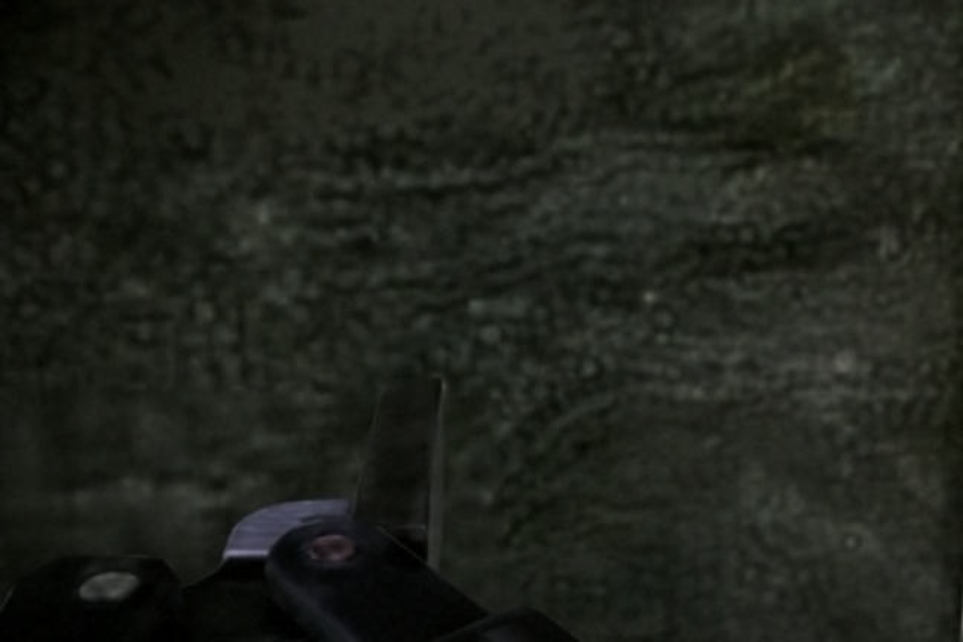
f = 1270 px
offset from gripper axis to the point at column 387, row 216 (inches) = left 2.3, up 0.3
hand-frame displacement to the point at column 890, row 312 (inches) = right 1.4, down 0.5, forward 2.8
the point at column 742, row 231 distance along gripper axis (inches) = 2.8
